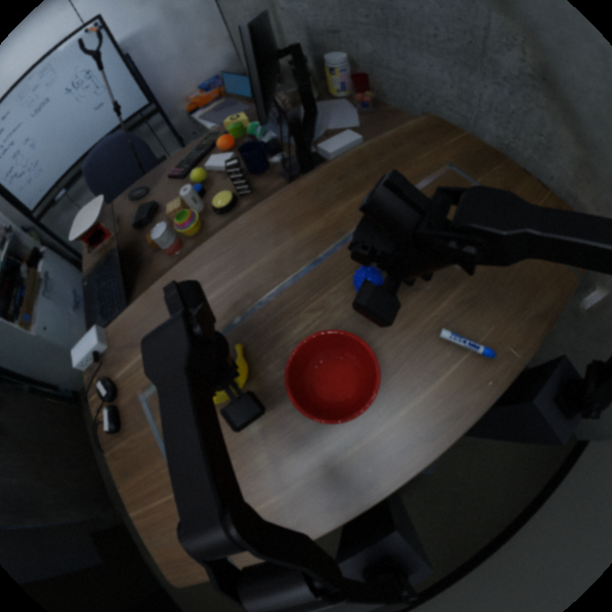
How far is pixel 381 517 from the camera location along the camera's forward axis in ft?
1.552

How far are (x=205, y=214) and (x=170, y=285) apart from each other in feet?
1.948

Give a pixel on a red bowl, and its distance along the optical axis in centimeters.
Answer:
(324, 383), 50.1 centimeters

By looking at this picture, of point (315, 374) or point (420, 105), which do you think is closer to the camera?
point (315, 374)

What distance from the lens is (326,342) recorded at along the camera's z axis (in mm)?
501

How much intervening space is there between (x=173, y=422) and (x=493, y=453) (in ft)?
4.855

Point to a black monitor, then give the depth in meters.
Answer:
(262, 56), 0.610 meters

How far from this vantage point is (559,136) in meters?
0.419

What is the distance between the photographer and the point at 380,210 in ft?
0.879

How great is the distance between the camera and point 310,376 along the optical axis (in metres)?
0.509

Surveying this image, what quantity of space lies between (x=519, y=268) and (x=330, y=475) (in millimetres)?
597

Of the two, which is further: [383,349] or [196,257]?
[196,257]

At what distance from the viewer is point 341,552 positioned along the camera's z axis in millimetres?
402

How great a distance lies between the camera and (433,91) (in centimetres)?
69.4

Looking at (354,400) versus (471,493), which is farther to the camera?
(471,493)

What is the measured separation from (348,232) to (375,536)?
2.163 feet

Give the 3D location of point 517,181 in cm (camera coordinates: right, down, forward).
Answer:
(62.5, -36.8, 59.1)

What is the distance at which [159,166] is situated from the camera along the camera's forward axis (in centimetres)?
105.6

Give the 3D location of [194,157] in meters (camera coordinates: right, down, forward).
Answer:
(-0.465, -0.617, 0.973)
